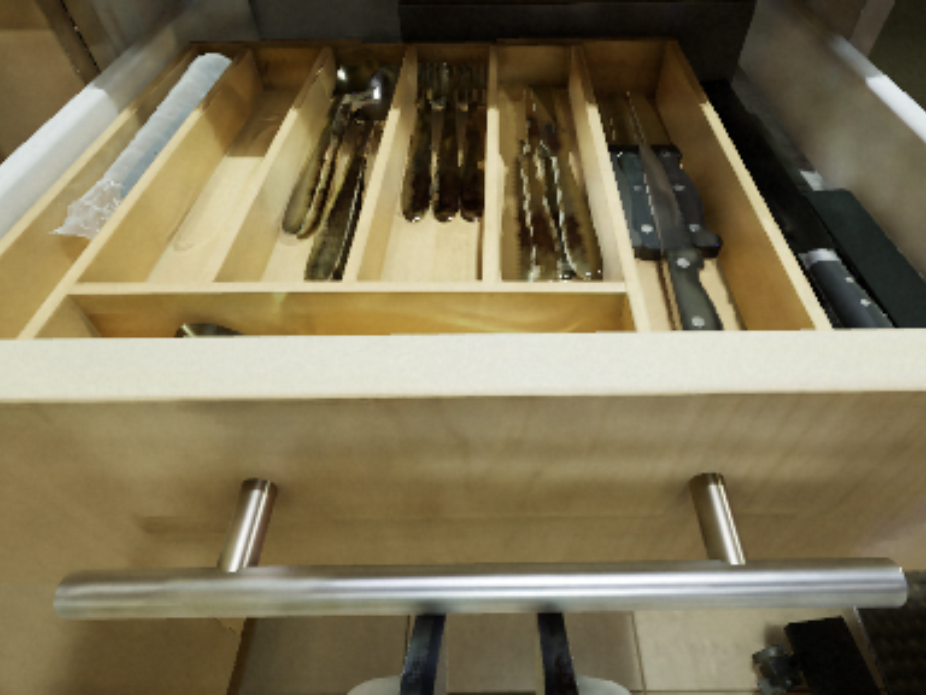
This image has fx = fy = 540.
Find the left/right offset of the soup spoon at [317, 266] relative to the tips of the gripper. Left: 8.8 cm
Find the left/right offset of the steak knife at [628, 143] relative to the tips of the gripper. Right: 9.3 cm
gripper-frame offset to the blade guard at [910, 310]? Right: 20.2 cm, then up: 8.5 cm, then forward: 12.6 cm
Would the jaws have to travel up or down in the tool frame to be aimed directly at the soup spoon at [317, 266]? Up
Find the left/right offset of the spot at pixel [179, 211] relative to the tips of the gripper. Left: 17.5 cm
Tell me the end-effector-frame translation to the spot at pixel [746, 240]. Right: 12.5 cm, then up: 11.9 cm, then forward: 13.4 cm
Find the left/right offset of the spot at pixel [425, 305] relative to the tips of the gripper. Left: 2.8 cm
